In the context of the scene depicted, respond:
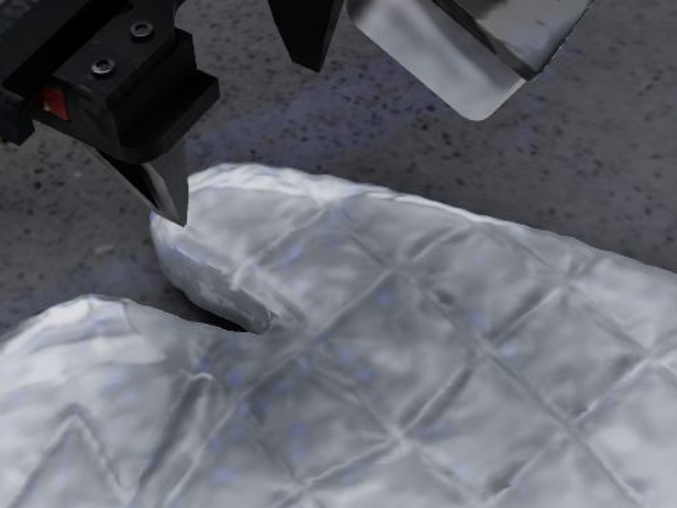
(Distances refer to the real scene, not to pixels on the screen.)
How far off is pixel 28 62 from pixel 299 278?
135 mm

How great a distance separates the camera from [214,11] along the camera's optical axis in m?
0.488

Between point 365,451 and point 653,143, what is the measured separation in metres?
0.162

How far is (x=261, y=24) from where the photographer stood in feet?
1.582

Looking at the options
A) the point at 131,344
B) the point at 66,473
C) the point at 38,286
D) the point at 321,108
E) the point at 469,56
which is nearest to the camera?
the point at 469,56

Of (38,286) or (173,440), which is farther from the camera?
(38,286)

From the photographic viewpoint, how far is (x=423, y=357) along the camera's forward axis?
0.363 m

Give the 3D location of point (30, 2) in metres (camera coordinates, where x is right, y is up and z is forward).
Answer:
(-0.075, 0.062, 0.308)

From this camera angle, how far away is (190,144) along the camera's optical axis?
0.446 metres

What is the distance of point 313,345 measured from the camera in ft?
1.213

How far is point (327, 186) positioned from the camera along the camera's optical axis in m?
0.405

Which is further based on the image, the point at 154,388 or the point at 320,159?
the point at 320,159

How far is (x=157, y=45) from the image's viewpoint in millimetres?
278

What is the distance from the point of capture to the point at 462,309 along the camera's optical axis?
37.4cm

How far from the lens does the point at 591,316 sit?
369mm

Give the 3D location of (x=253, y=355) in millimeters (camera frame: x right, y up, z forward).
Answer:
(-25, -30, 368)

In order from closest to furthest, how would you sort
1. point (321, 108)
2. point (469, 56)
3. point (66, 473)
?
point (469, 56) → point (66, 473) → point (321, 108)

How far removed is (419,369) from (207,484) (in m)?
0.069

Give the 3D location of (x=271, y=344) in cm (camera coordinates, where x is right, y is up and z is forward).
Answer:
(-2.0, -2.7, 37.1)

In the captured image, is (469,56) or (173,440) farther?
(173,440)

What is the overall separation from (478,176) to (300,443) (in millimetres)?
127

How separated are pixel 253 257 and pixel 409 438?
0.080 m

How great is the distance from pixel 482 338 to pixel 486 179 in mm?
79
